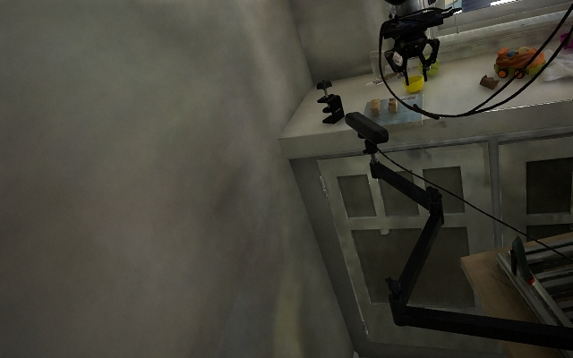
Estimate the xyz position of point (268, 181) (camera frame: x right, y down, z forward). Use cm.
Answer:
(-5.1, 0.6, 112.5)

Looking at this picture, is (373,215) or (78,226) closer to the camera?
(78,226)

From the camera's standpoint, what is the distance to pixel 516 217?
1135mm

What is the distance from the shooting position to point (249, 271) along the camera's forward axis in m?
0.980

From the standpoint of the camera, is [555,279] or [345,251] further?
[345,251]

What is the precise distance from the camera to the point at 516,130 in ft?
3.268

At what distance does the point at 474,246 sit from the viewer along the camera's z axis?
1.234 metres

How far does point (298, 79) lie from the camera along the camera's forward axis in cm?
143.1

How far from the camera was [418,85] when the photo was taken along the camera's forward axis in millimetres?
1198

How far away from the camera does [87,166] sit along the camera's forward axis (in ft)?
1.935

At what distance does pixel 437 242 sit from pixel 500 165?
334mm

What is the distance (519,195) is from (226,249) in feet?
2.599

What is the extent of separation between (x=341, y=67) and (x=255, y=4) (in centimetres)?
45.4

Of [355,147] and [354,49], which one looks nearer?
[355,147]

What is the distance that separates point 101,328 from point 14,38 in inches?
15.95

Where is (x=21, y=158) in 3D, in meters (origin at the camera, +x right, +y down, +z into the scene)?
(-0.327, -0.025, 0.504)

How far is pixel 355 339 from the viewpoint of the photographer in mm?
1661
